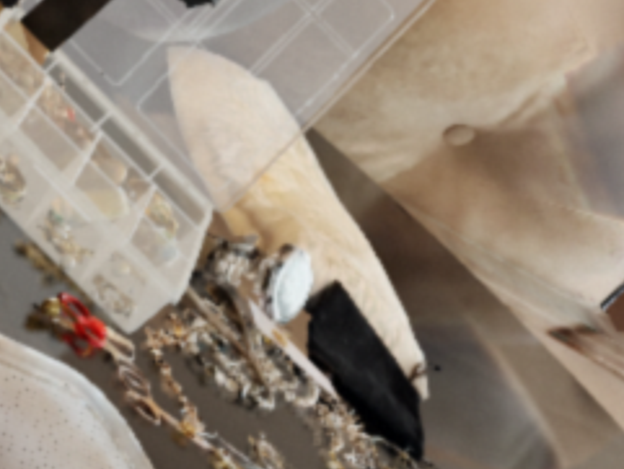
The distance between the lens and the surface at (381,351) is 9.3 feet.
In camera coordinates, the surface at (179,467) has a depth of 8.0 feet.
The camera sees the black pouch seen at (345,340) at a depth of 9.2 feet.
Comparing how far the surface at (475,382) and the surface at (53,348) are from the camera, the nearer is the surface at (53,348).
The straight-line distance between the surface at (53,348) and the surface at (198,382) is 0.6 feet.
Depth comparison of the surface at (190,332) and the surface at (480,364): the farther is the surface at (480,364).
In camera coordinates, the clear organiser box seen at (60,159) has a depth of 8.4 feet.
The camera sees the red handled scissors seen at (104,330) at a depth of 8.2 feet.
